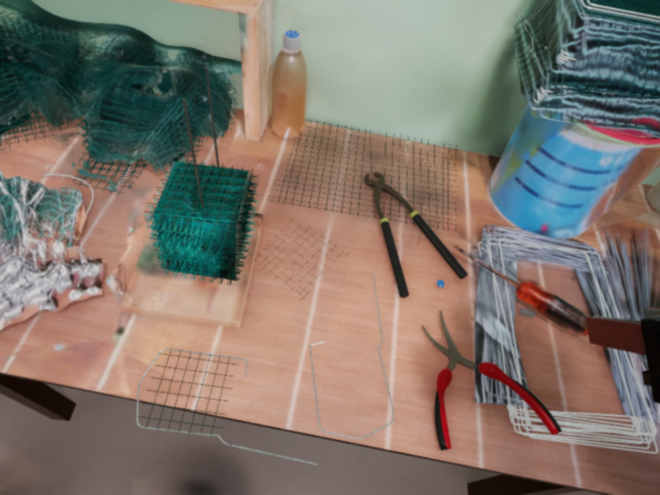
How far off is the spot at pixel column 64, row 47 from the spot at pixel column 617, row 367 (millimetres)? Just the number. -> 965
What's farther from the viewpoint: the spot at pixel column 210, row 217 or the spot at pixel column 79, row 32? -> spot at pixel column 79, row 32
Tell me the distance from the viewpoint to the spot at pixel column 64, row 47. [millimetres] Just the number. -> 683
What distance is there between the spot at pixel column 580, row 326 and the spot at pixel column 79, row 32 (millimetres)? Just the number. -> 903
